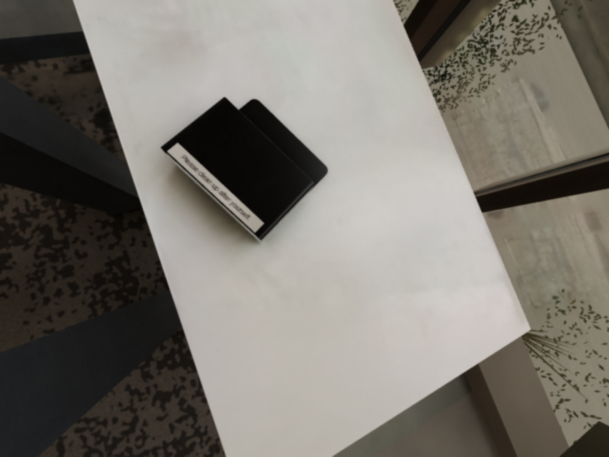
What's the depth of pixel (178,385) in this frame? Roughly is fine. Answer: 85 cm
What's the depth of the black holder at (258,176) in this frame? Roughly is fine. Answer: 21 cm
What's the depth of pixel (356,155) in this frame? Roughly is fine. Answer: 28 cm
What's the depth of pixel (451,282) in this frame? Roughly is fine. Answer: 28 cm
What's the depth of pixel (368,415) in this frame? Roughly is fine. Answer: 24 cm
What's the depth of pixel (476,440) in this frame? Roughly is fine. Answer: 108 cm
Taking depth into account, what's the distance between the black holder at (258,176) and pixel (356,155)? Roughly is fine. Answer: 14 cm
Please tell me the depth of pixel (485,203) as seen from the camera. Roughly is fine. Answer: 85 cm
